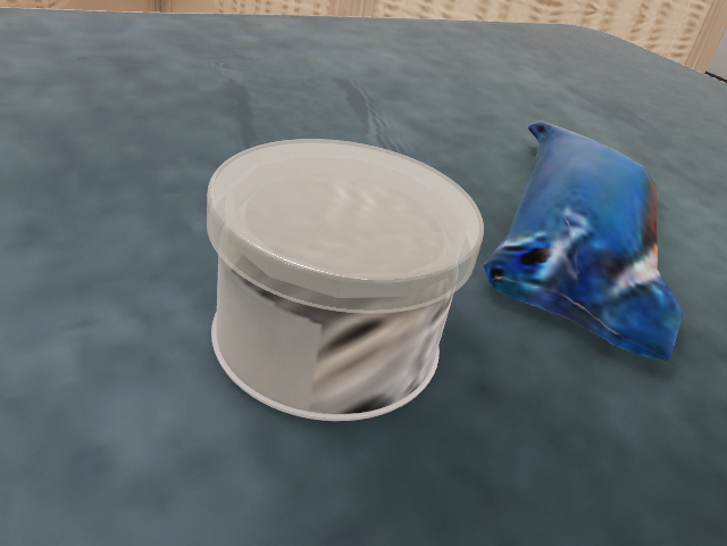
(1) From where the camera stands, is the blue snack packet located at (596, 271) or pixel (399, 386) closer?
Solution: pixel (399, 386)
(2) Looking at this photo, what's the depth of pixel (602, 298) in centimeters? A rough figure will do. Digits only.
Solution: 18
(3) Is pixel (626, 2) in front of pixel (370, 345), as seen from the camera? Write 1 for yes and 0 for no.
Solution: 0
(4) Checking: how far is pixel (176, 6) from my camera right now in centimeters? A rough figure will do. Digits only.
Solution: 111
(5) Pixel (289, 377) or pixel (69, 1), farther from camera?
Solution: pixel (69, 1)
